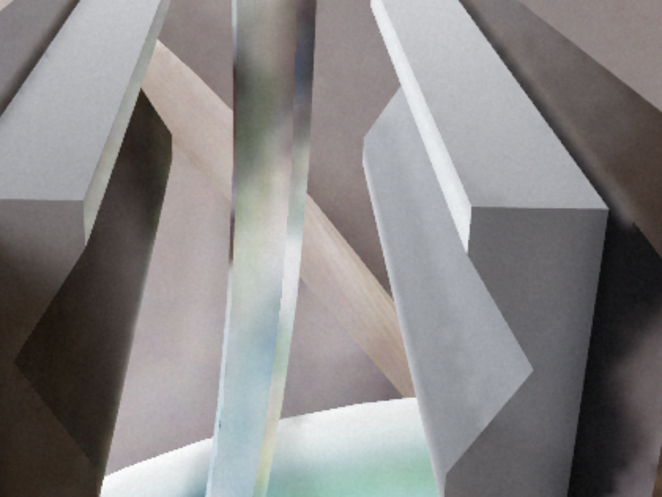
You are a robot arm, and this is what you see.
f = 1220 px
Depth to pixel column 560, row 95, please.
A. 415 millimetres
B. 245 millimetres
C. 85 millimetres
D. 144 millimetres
C
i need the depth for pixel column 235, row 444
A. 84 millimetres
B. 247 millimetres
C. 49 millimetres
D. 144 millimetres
D
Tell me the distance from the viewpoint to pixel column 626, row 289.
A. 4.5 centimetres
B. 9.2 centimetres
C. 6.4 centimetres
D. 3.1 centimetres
C
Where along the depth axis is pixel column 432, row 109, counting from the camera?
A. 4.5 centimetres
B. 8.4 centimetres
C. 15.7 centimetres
B
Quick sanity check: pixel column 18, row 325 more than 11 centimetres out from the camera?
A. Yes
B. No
B
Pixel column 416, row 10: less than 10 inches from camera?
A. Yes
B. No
A
